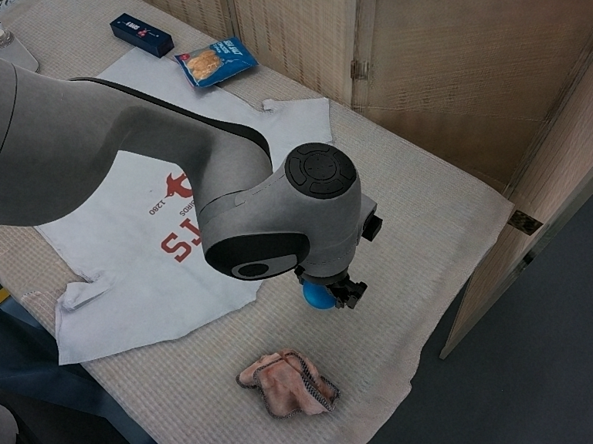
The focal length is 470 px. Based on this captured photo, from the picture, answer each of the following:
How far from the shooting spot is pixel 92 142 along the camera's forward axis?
12.97 inches

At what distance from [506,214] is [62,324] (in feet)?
2.68

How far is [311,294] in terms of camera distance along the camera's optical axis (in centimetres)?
71.5

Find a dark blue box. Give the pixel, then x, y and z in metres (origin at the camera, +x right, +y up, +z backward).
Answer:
(147, 42), at (-0.354, 0.426, -1.108)

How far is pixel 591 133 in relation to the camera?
2.340ft

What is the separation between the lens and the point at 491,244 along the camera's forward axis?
2.737 feet

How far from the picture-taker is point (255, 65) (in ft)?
3.46

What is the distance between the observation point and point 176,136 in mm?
467

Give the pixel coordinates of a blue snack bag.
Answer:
(227, 60)

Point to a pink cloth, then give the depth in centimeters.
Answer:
(297, 390), 69.9 centimeters

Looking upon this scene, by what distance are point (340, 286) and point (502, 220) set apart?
390 mm

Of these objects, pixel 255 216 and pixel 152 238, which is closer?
pixel 255 216

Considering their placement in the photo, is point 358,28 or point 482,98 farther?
point 482,98

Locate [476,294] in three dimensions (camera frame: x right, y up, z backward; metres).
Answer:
(0.485, -0.195, -1.262)

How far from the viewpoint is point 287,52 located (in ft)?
3.68

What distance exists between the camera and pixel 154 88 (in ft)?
3.54

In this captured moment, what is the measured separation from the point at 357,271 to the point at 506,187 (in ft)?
2.63

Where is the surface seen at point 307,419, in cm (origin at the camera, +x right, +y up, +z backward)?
(1.7, -30.3, -71.5)

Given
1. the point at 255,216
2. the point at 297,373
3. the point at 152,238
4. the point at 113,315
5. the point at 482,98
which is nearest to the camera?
the point at 255,216

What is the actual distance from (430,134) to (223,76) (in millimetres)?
514
